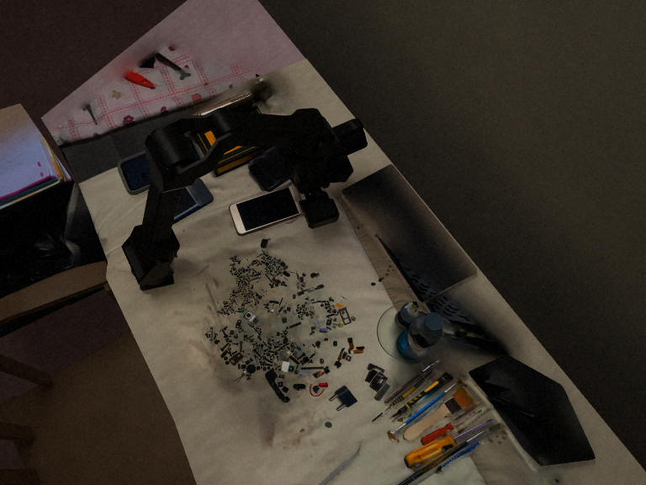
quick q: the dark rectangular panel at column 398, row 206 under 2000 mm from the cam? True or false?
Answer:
True
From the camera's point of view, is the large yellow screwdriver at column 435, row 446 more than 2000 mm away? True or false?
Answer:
False
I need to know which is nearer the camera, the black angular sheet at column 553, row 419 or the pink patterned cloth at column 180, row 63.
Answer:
The black angular sheet
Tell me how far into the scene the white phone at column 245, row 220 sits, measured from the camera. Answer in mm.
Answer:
About 1152 mm
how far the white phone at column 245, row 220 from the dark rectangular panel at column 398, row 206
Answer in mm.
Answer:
About 317 mm
